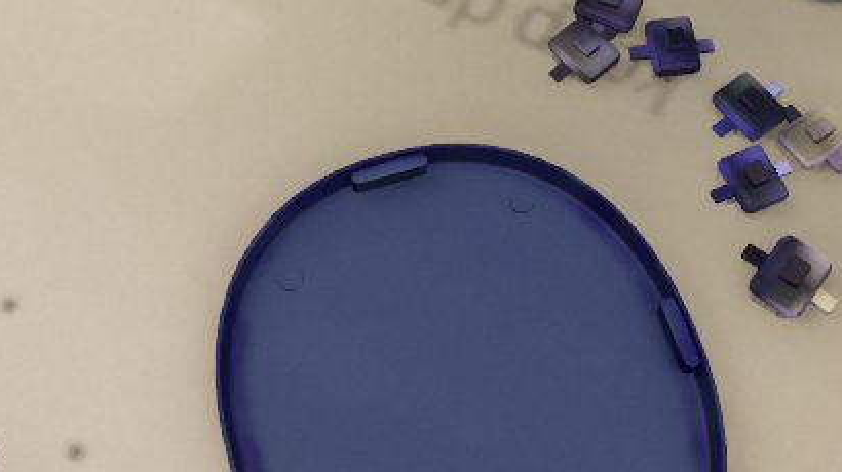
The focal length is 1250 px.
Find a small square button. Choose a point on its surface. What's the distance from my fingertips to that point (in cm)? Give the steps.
Where the fingertips would meet: at (460, 471), depth ~ 13.3 cm
Small square button: at (793, 259), depth ~ 18.9 cm
Forward = object depth - fingertip depth = 18.9 - 13.3 = 5.6 cm
Right of the fingertips ~ 5.3 cm
Down from the fingertips ~ -2.5 cm
Total distance = sqrt(forward**2 + right**2 + down**2) = sqrt(5.6**2 + 5.3**2 + (-2.5)**2) = 8.1 cm
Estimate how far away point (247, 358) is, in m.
0.185
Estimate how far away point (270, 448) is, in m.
0.180
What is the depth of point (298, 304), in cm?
18.8
